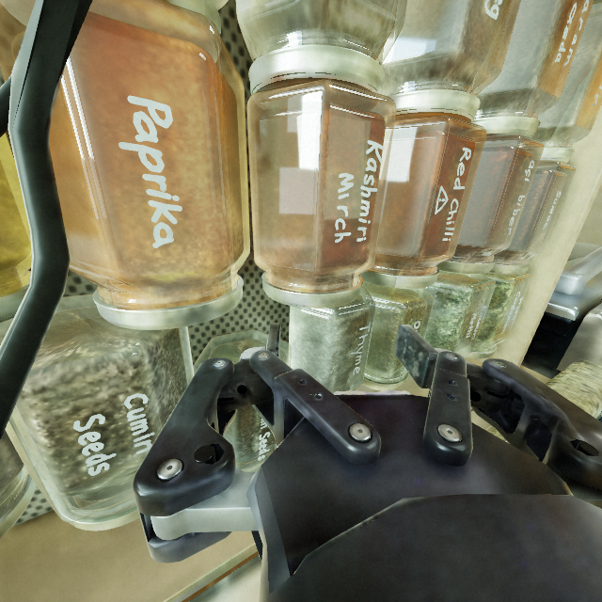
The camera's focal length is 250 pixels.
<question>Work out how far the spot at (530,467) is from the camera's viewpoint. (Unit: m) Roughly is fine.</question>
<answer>0.07m</answer>
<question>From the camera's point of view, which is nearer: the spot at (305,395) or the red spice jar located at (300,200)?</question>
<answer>the spot at (305,395)</answer>
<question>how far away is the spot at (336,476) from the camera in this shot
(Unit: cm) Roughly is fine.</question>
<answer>7cm</answer>
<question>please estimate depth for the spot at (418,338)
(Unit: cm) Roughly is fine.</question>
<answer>14cm</answer>
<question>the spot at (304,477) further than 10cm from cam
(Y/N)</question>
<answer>N</answer>
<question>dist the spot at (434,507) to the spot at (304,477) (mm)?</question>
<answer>37mm</answer>
